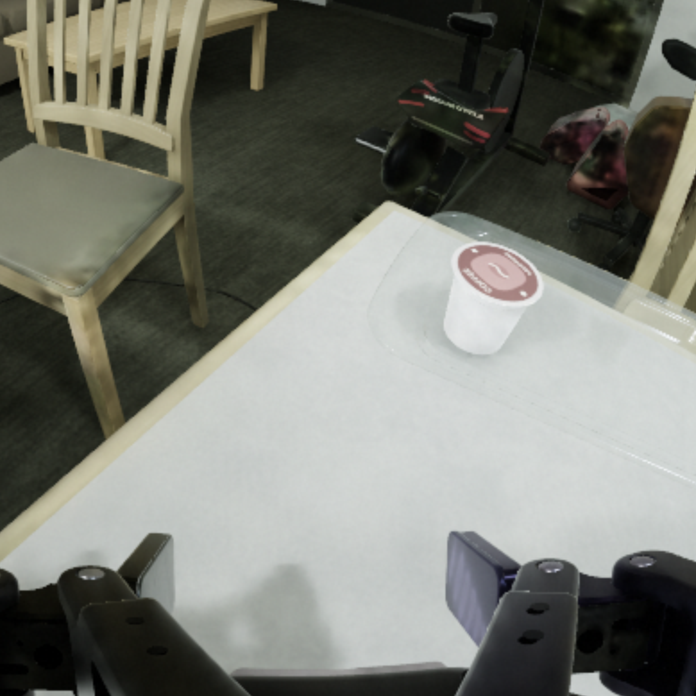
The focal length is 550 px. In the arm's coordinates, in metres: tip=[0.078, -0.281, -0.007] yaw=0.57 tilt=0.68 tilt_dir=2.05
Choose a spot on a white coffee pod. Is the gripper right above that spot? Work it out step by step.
White coffee pod: at (507, 292)
Going straight down, the gripper lands at: (292, 623)
Offset right in the picture: about 0.103 m
Offset up in the picture: about 0.140 m
Picture right, in the arm's axes = (cos(yaw), sin(yaw)) = (cos(0.57), sin(0.57)) = (0.842, 0.540)
Picture up, in the arm's axes = (-sin(yaw), cos(yaw)) = (-0.540, 0.842)
Move = offset right * picture right + offset up * picture up = 0.103 * (0.842, 0.540) + 0.140 * (-0.540, 0.842) = (0.011, 0.174) m
Target = tip + move = (0.078, -0.281) + (0.011, 0.174) = (0.089, -0.107) m
Distance to move = sqrt(0.011^2 + 0.174^2) = 0.174 m
Lined up (within 0.02 m)? 0.174 >= 0.02, so no
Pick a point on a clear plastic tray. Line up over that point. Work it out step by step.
Clear plastic tray: at (679, 367)
Going straight down, the gripper lands at: (292, 623)
Offset right in the picture: about 0.246 m
Offset up in the picture: about 0.131 m
Picture right, in the arm's axes = (cos(yaw), sin(yaw)) = (cos(0.57), sin(0.57)) = (0.842, 0.540)
Picture up, in the arm's axes = (-sin(yaw), cos(yaw)) = (-0.540, 0.842)
Move = offset right * picture right + offset up * picture up = 0.246 * (0.842, 0.540) + 0.131 * (-0.540, 0.842) = (0.136, 0.243) m
Target = tip + move = (0.078, -0.281) + (0.136, 0.243) = (0.214, -0.038) m
Distance to move = sqrt(0.136^2 + 0.243^2) = 0.278 m
Already lined up (within 0.02 m)? 0.278 >= 0.02, so no
